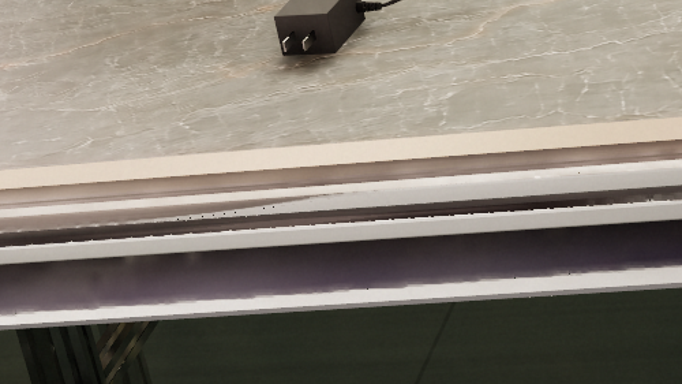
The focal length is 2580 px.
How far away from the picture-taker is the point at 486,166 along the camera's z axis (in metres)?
1.35

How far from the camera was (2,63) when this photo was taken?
1.60 metres

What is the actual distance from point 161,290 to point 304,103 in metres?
0.13

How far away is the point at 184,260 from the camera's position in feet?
4.86

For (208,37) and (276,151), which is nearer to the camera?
(276,151)

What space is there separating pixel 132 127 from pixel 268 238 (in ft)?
0.41

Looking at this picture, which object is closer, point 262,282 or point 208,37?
point 262,282

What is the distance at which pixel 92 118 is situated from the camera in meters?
1.49

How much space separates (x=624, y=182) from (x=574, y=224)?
37mm

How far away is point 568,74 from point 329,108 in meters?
0.13

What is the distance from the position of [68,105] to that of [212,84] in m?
0.09

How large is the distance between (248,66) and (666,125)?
292mm

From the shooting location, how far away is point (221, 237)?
1.39 metres

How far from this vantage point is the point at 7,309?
57.97 inches

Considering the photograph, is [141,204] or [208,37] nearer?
[141,204]

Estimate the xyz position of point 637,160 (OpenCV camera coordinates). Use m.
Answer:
(0.153, -0.016, 1.330)

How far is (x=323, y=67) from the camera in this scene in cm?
148.1

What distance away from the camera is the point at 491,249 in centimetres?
140.8

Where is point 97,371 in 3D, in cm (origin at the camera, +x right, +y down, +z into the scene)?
(-23.9, 17.6, 253.4)

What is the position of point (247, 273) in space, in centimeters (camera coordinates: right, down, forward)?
(-5.2, 4.6, 144.6)

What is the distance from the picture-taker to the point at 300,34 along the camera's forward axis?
149.9cm
